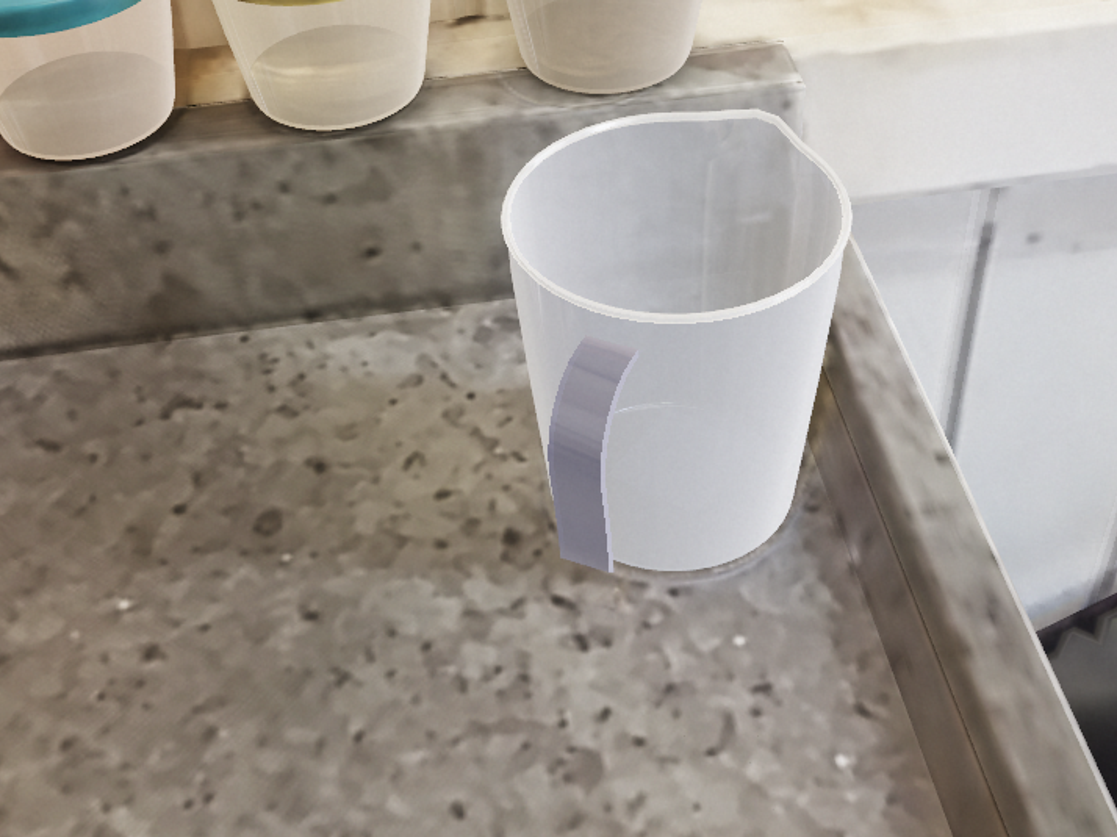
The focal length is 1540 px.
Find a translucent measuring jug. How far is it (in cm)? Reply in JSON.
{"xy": [684, 379], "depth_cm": 38.4}
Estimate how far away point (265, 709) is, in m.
0.423
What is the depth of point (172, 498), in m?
0.482
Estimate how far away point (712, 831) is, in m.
0.389
